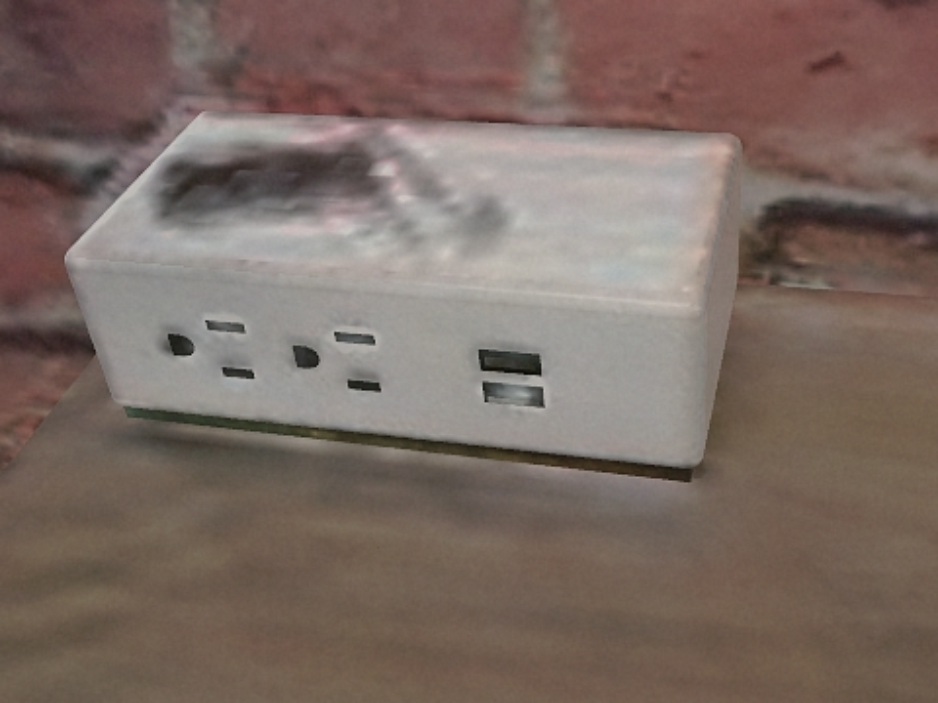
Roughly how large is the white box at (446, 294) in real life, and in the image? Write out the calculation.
Physical size ≈ 14.2 cm
Edges: (70, 277), (732, 308)
Apparent size = √((732 - 70)² + (308 - 277)²) = 663 px
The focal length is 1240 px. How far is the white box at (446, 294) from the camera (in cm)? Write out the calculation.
Depth = focal length × physical size / apparent size = 1240 × 14.2 / 663 = 26.6 cm
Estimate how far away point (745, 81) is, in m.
0.31
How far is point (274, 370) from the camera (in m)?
0.27
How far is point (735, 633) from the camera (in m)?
0.23
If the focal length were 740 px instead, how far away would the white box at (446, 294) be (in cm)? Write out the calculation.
Depth = focal length × physical size / apparent size = 740 × 14.2 / 663 = 15.8 cm
